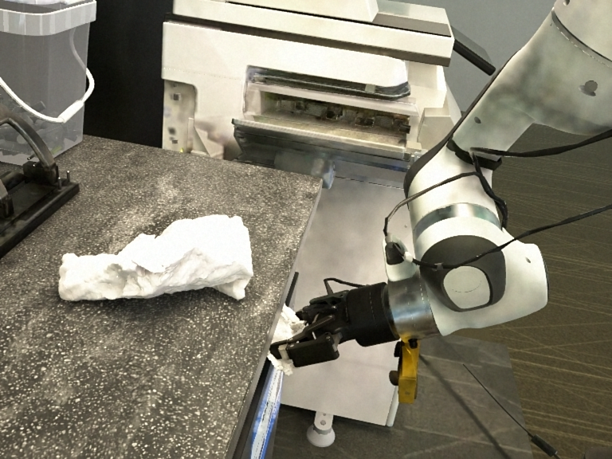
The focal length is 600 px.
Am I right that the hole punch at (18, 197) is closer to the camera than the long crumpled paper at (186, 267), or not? No.
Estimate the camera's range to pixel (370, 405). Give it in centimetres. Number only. 162.1
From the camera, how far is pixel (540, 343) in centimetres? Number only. 217.0
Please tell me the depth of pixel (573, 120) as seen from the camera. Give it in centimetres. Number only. 48.7
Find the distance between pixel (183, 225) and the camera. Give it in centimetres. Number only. 66.4
